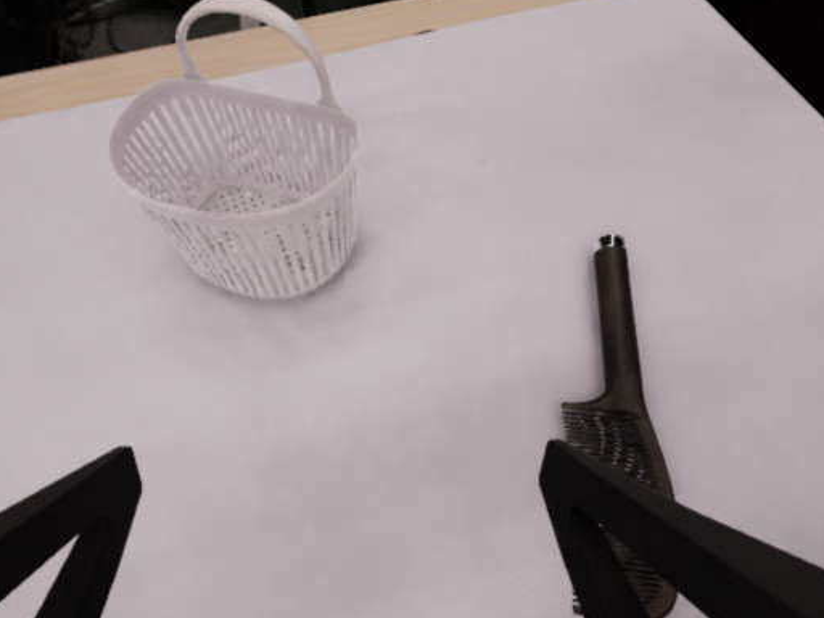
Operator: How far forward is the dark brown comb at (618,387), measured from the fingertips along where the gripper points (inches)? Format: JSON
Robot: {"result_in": 4.8}
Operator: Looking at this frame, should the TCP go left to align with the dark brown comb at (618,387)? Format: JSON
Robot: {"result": false}
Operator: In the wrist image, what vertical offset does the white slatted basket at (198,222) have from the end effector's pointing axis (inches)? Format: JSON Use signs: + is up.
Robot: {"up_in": 1.0}
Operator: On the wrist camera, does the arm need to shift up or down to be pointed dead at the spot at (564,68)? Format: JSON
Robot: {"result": "up"}
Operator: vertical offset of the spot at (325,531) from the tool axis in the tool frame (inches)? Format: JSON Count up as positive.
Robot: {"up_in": -5.1}
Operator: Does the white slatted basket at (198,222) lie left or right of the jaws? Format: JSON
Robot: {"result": "left"}
